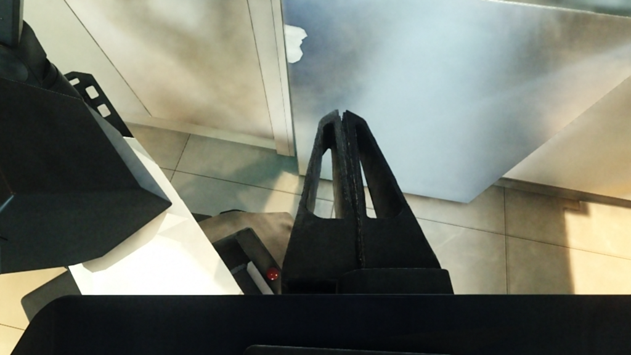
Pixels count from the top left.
1. Find the depth of the spot at x=462, y=87. Answer in millimetres. Answer in JSON.
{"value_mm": 667}
2. i need the depth for the spot at x=133, y=97
Answer in millimetres. Answer in JSON.
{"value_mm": 1117}
3. Tell me how far into the scene the spot at x=146, y=188 sits, measured from the camera. Answer in millimetres. Answer in JSON.
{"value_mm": 205}
4. Which is more close to camera, the spot at x=73, y=107 or the spot at x=460, y=113? Answer in JSON.
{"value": "spot at x=73, y=107"}
5. At what distance from the camera does the spot at x=187, y=225 appear, in millimetres? Answer in JSON.
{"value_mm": 245}
6. what is distance of the spot at x=438, y=68 to the camera
Answer in millimetres. Answer in JSON.
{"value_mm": 633}
7. How far do you reckon the spot at x=462, y=87 is from the spot at x=73, y=107, in millimetres? Answer in JSON.
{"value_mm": 652}
